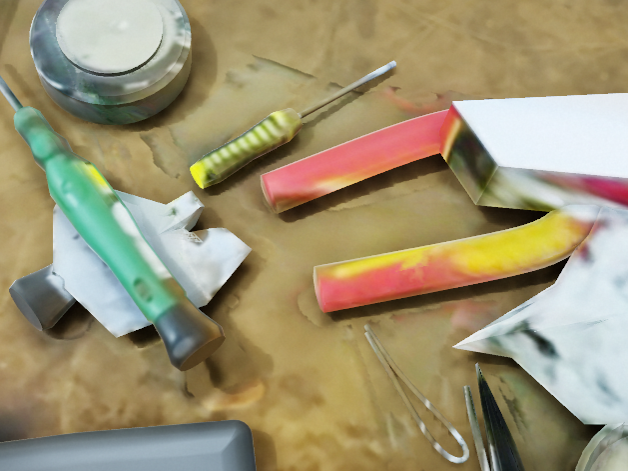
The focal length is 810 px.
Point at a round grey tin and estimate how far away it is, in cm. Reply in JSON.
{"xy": [134, 32], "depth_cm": 26.9}
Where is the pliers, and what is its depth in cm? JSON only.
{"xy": [432, 265], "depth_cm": 24.8}
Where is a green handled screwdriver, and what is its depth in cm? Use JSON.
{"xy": [190, 325], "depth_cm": 22.4}
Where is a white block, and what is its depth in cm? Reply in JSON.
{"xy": [555, 170], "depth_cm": 24.1}
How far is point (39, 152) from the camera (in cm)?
24.5
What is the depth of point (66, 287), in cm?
24.2
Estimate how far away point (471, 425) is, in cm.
24.5
